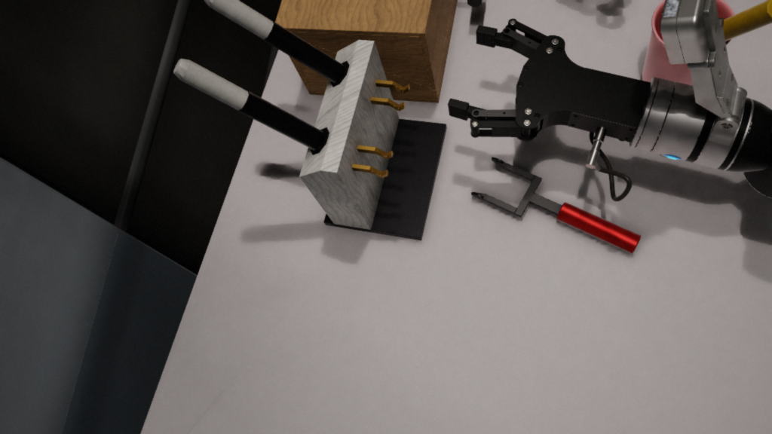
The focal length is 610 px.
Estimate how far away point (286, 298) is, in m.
0.596
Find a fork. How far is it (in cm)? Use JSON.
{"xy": [583, 223], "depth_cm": 55.2}
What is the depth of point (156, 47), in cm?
103.3
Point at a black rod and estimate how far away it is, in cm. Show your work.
Pixel: (280, 115)
Endpoints: (175, 65), (322, 143)
Size in pixels = √((322 - 175)² + (143 - 65)²) = 166 px
Real size ≈ 12.5 cm
Depth = focal length · real size / size in pixels = 610 · 12.5 / 166 = 45.9 cm
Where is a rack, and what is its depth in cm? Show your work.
Pixel: (399, 160)
Endpoints: (355, 229), (389, 80)
Size in pixels = √((389 - 355)² + (229 - 80)²) = 153 px
Real size ≈ 14.7 cm
Depth = focal length · real size / size in pixels = 610 · 14.7 / 153 = 58.6 cm
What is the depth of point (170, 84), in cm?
108.0
